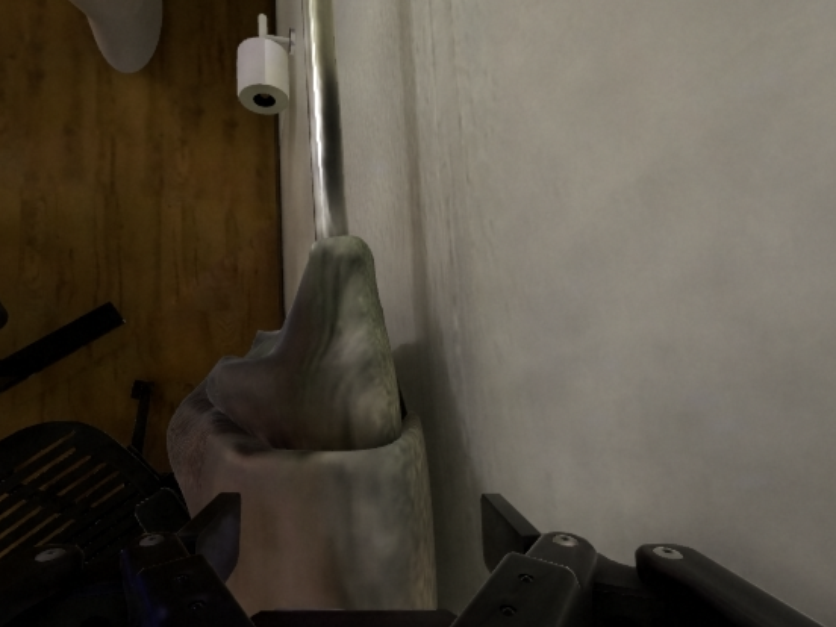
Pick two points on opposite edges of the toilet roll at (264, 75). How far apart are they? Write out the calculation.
Physical size ≈ 10.2 cm
Opposite edges: (238, 77), (287, 75)
Apparent size = √((287 - 238)² + (77 - 75)²) = 49 px
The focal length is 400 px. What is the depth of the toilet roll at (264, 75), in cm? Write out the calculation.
Distance from the camera = focal length × physical size / apparent size = 400 × 10.2 / 49 = 83.3 cm
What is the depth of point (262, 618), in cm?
6.6
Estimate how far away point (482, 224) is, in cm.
20.1
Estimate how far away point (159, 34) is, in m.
1.30
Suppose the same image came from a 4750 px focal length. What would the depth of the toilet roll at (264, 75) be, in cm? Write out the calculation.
Distance from the camera = focal length × physical size / apparent size = 4750 × 10.2 / 49 = 988.8 cm
